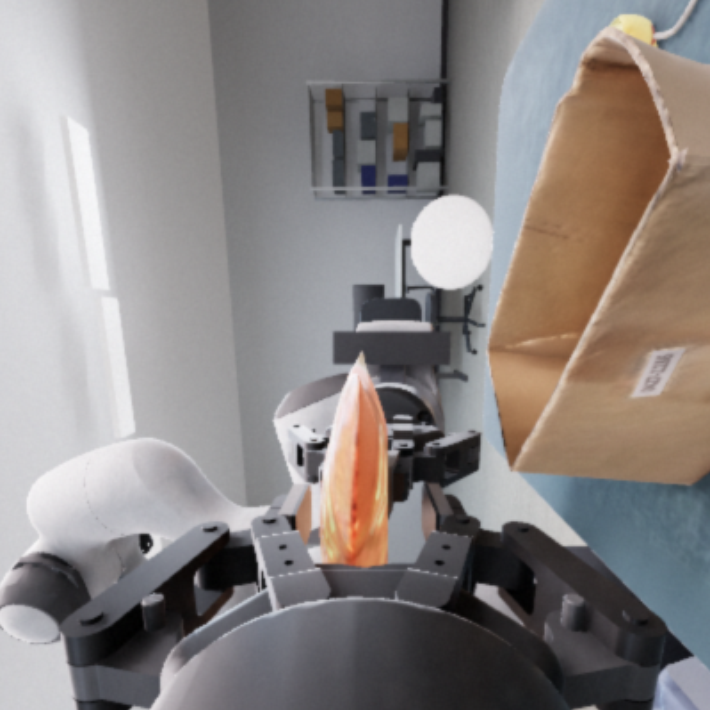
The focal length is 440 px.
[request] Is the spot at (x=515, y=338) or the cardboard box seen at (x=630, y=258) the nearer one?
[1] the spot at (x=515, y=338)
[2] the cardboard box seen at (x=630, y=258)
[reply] [2] the cardboard box seen at (x=630, y=258)
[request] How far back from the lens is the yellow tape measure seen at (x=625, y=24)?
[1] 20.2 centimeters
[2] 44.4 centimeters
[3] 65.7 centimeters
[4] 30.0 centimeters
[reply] [2] 44.4 centimeters
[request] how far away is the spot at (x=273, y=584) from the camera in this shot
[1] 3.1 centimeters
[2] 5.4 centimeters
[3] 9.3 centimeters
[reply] [3] 9.3 centimeters
